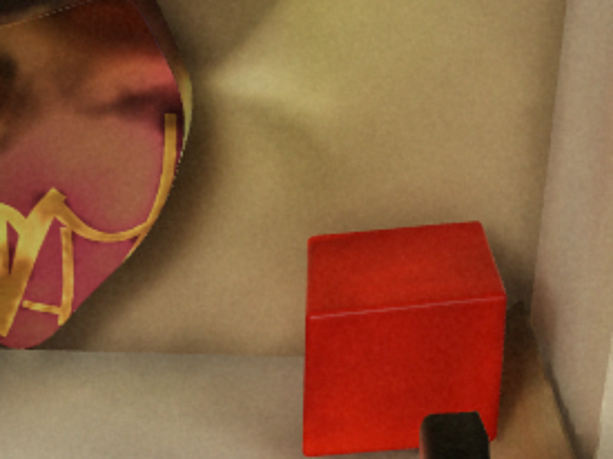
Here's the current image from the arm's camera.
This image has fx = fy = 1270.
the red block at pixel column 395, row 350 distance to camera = 22 cm
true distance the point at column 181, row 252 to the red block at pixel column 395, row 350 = 5 cm
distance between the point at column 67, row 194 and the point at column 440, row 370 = 7 cm
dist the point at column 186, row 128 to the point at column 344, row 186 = 3 cm
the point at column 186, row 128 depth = 23 cm
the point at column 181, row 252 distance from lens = 25 cm
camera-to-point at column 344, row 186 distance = 24 cm
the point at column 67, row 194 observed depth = 23 cm
